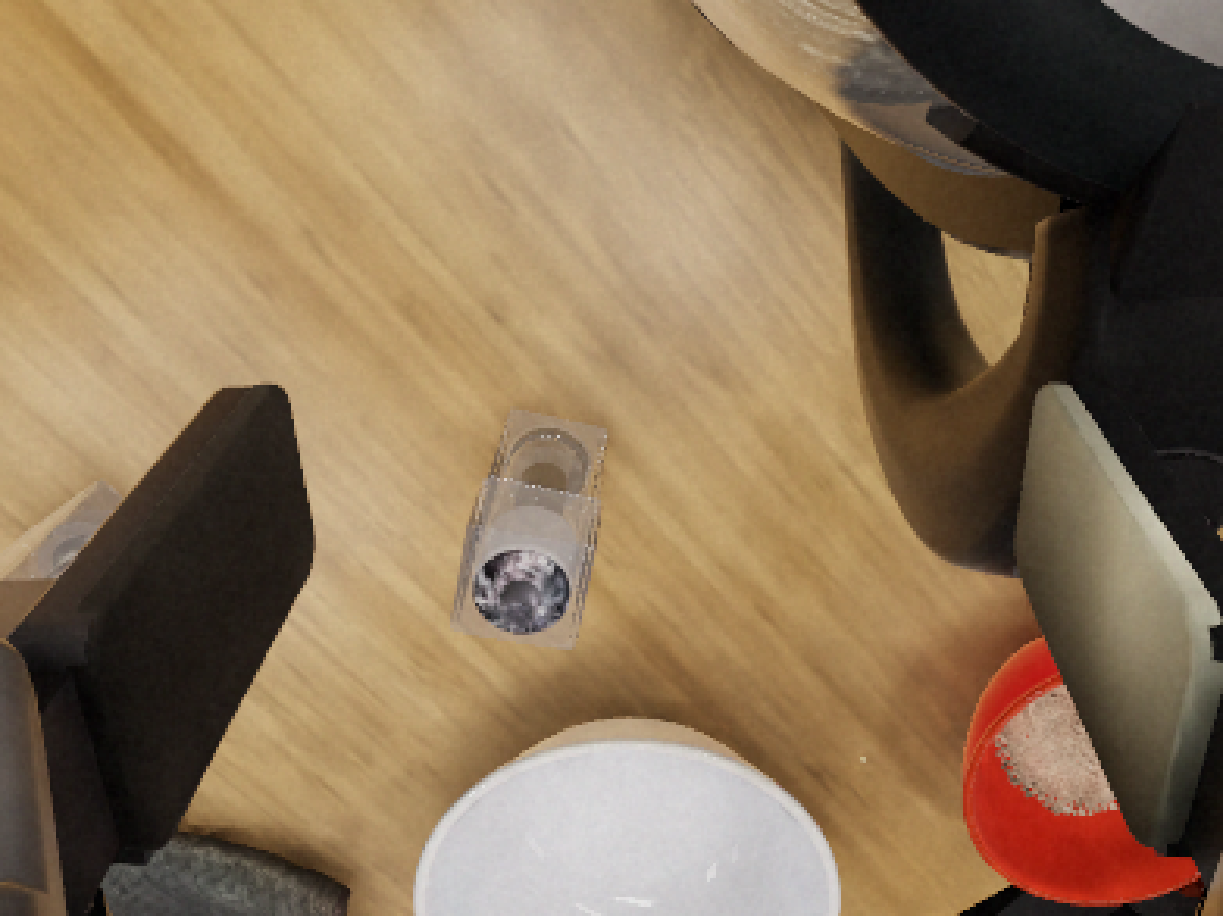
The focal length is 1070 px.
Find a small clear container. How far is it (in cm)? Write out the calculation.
Location: (558, 495)
Endpoints: (469, 516), (597, 542)
Apparent span = √((597 - 469)² + (542 - 516)²) = 131 px
Actual span ≈ 3.7 cm
Depth = focal length · actual span / apparent span = 1070 · 3.7 / 131 = 30.2 cm
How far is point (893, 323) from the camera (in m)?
0.25
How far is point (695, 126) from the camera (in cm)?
34.0
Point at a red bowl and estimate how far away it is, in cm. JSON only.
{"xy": [1083, 867], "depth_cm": 40.1}
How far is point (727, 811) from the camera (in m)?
0.43
